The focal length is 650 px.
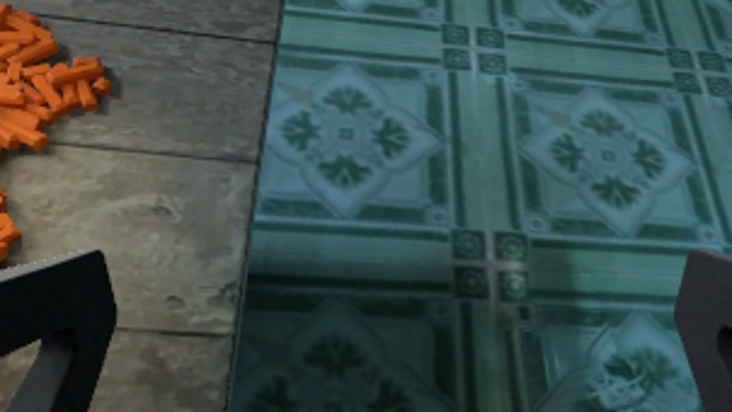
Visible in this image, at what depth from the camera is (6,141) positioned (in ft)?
1.146

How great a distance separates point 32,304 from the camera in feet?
0.297

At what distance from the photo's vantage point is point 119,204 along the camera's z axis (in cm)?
34.7

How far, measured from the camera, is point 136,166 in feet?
1.185

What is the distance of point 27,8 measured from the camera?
412 millimetres

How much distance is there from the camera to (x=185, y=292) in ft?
1.067

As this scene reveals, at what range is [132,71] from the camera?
39.6cm

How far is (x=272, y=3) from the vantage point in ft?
1.447
